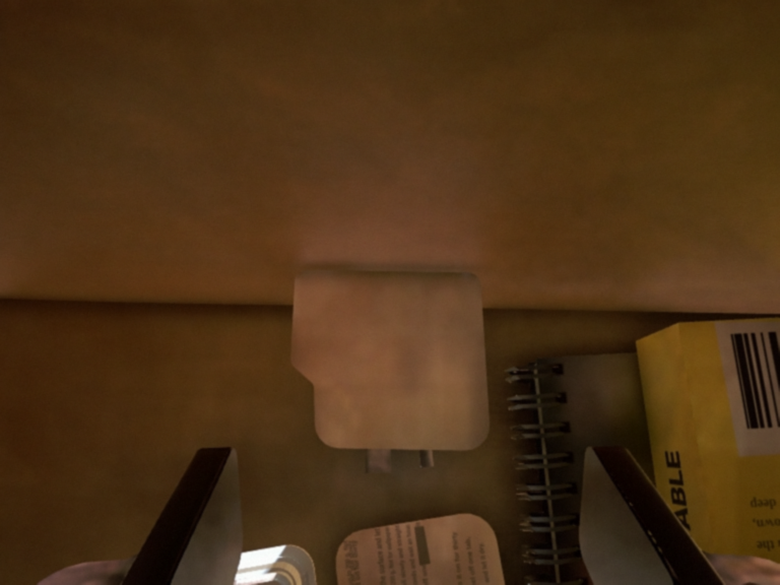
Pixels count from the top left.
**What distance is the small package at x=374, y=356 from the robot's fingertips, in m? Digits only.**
0.045

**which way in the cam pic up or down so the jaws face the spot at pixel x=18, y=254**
up

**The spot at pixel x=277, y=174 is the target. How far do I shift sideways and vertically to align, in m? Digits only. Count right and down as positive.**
-0.023, -0.055

